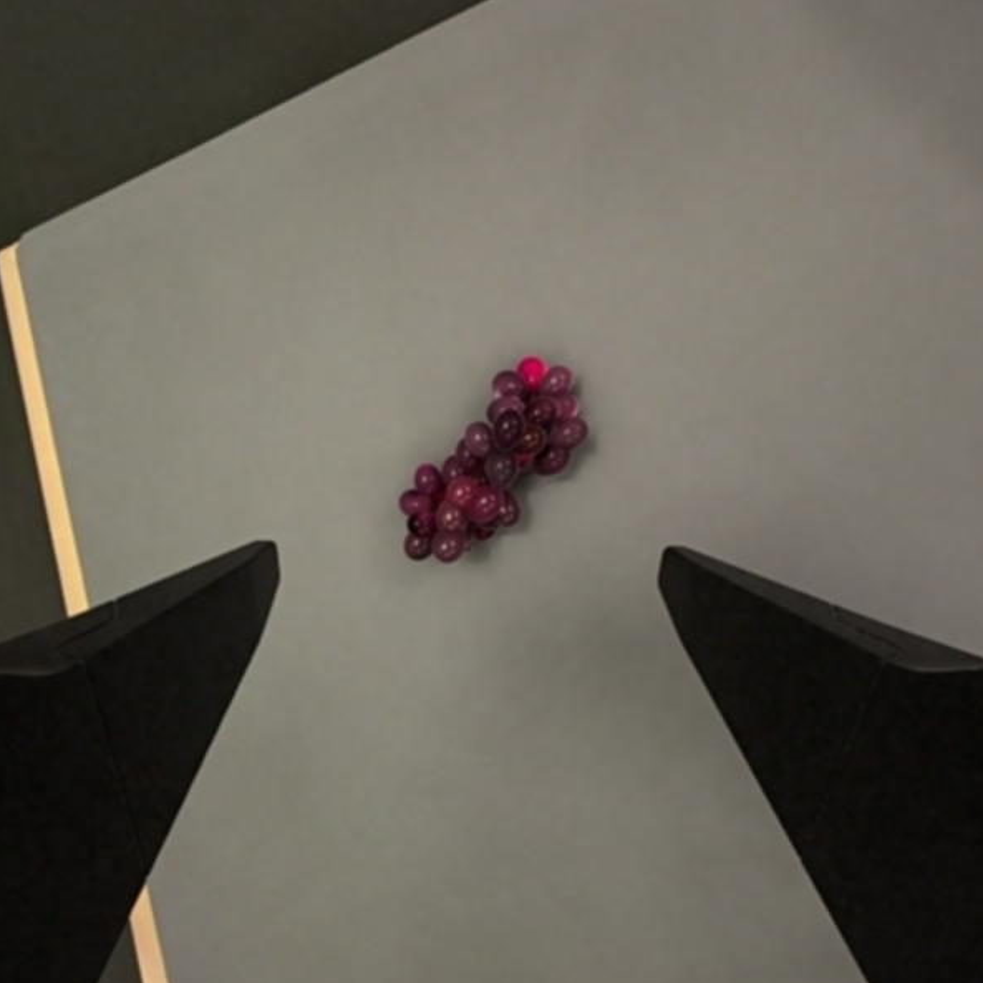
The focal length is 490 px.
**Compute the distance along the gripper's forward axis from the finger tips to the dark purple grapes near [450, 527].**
0.142 m

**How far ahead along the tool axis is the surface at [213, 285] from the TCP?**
0.294 m

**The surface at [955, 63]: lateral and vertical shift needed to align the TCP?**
right 0.267 m, up 0.174 m

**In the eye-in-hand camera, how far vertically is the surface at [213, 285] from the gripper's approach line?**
up 0.068 m

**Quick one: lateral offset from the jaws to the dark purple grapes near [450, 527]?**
left 0.004 m

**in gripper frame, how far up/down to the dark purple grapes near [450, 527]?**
down 0.058 m

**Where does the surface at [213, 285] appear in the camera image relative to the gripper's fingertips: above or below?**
above

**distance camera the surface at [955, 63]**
0.257 m

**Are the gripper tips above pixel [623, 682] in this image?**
yes

